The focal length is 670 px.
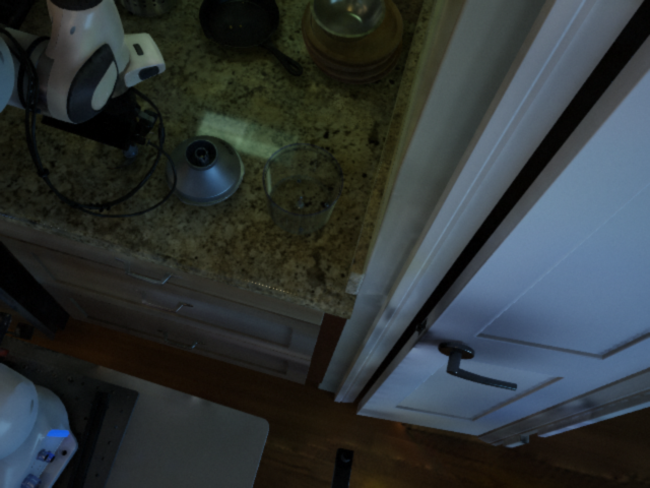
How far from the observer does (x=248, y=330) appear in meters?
1.513

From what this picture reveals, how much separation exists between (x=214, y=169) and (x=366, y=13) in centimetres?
42.9

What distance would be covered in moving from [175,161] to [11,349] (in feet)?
1.378

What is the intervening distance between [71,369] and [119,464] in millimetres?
179

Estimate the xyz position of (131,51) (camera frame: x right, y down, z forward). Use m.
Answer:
(-0.283, -0.281, 0.973)

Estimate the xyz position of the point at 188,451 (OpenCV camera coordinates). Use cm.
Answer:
(-22.2, 33.8, 108.4)

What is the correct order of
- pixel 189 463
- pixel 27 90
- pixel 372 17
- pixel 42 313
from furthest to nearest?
pixel 42 313 > pixel 372 17 > pixel 189 463 > pixel 27 90

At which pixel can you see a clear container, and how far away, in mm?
(305, 201), 1197 mm

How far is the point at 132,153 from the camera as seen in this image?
1.188 m

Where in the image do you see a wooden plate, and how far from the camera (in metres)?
(332, 66), 1.261 metres

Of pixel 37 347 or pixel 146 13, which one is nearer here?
pixel 37 347

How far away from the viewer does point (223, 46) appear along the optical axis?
128.5cm

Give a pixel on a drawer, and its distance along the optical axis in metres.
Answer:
(201, 337), 1.695 metres

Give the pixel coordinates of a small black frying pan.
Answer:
(242, 34)

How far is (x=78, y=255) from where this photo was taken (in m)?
1.300

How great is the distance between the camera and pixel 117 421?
1.079 metres

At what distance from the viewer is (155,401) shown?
1111 millimetres

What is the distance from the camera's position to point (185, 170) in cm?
113.2

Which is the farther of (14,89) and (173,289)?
(173,289)

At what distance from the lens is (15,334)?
114.5cm

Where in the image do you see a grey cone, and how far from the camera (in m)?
[218,177], 1.139 m
